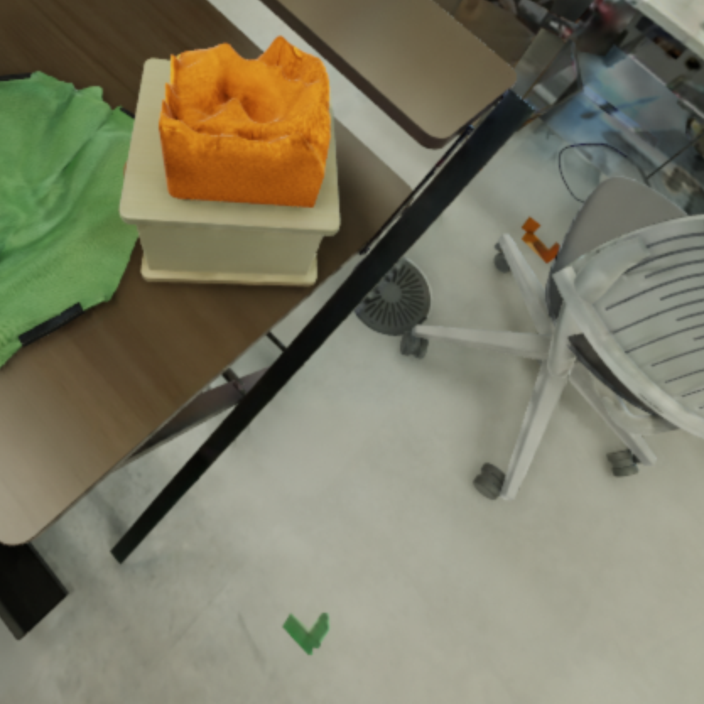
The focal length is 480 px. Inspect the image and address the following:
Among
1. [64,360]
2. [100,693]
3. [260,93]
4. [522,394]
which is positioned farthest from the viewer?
[522,394]

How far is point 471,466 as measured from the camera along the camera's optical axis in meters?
1.205

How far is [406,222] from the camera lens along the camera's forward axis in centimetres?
50.6

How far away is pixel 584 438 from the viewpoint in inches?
50.91

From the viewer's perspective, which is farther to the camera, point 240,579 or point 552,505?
point 552,505

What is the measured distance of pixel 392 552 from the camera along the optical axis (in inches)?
44.21

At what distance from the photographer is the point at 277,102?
0.299 m

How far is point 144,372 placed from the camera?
0.401 metres

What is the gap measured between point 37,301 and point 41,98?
0.673ft

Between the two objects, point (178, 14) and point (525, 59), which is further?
point (525, 59)

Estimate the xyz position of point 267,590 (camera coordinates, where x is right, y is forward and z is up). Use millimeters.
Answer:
(-158, 1055, -423)

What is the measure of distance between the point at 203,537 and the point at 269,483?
149 millimetres

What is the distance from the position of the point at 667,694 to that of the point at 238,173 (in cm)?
141.4

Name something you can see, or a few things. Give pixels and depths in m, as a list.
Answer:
- green cloth (17,166): 0.409 m

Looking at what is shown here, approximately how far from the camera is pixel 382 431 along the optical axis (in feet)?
3.852

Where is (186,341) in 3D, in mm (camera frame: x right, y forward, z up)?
(-137, 414, 15)

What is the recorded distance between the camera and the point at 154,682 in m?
0.986

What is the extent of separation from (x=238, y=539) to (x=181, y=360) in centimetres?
73.8
